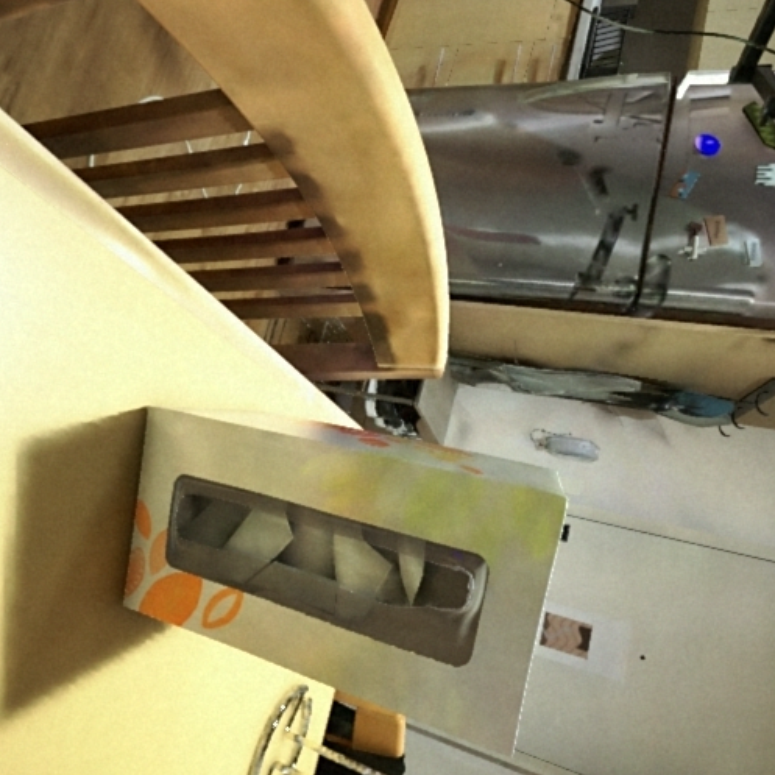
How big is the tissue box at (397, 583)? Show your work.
True size ≈ 22.2 cm
Edge pixels: (134, 525), (542, 615)
Size in pixels = sqrt((542 - 134)^2 + (615 - 525)^2) = 418 px
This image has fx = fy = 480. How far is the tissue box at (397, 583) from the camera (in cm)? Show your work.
Depth = focal length * true size / size in pixels = 480 * 22.2 / 418 = 25.5 cm
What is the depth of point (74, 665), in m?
0.263
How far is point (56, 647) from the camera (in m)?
0.250
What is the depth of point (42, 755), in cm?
25.5
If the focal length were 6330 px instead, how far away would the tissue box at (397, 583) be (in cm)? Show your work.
Depth = focal length * true size / size in pixels = 6330 * 22.2 / 418 = 336.2 cm
